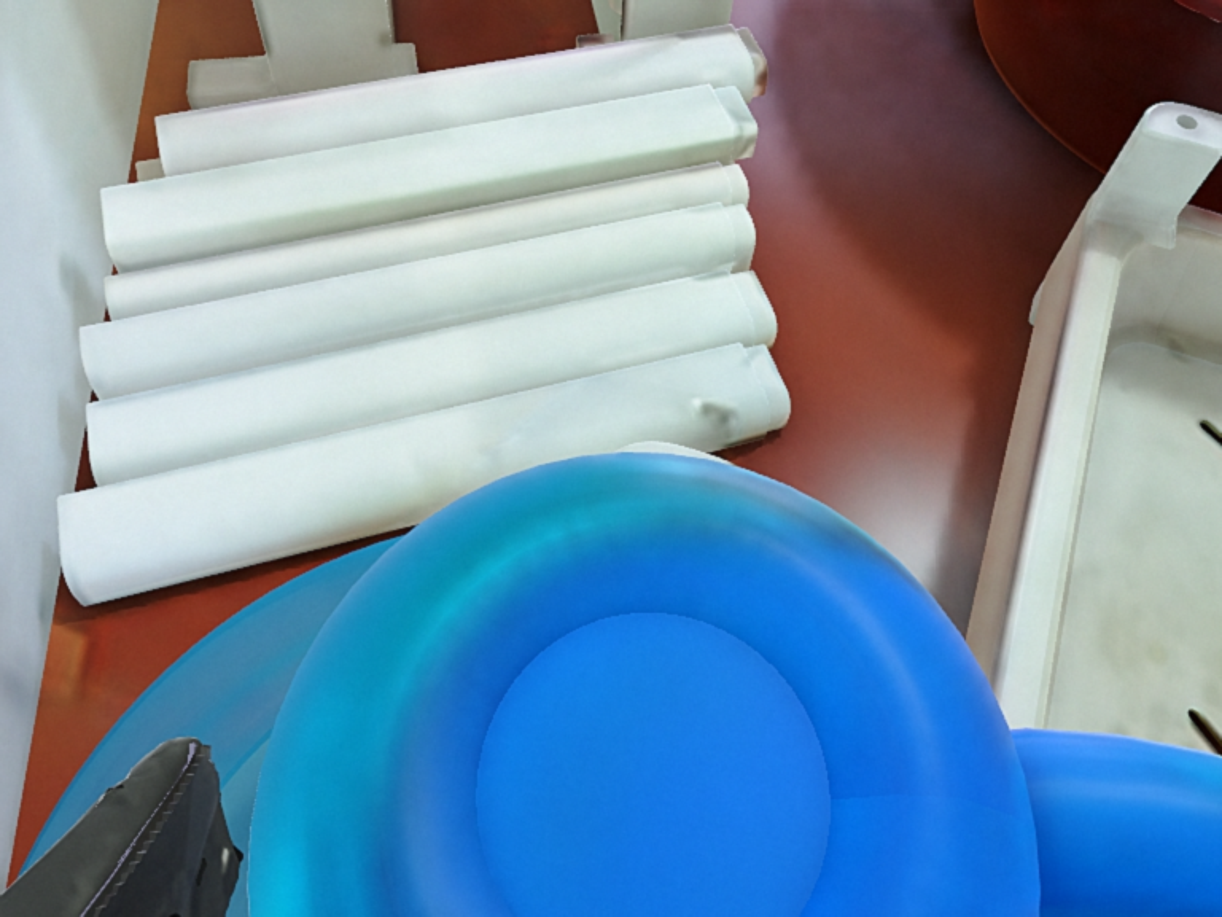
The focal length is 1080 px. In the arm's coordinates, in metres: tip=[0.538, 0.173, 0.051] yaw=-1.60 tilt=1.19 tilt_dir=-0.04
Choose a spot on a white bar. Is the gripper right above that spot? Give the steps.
White bar: at (128, 561)
Spot straight below the gripper: (547, 804)
Gap right in the picture ≈ -0.127 m
Gap up in the picture ≈ 0.115 m
Picture right, in the arm's axes = (cos(yaw), sin(yaw)) = (cos(-1.60), sin(-1.60)) = (-0.029, -1.000)
Picture up, in the arm's axes = (-sin(yaw), cos(yaw)) = (1.000, -0.029)
Move = gap right × picture right + gap up × picture up = -0.127 × (-0.029, -1.000) + 0.115 × (1.000, -0.029) = (0.119, 0.124) m
Goal = tip + move = (0.538, 0.173) + (0.119, 0.124) = (0.657, 0.297) m
Distance to move = √(0.119² + 0.124²) = 0.172 m
Lined up (within 0.02 m)? 0.172 ≥ 0.02, so no
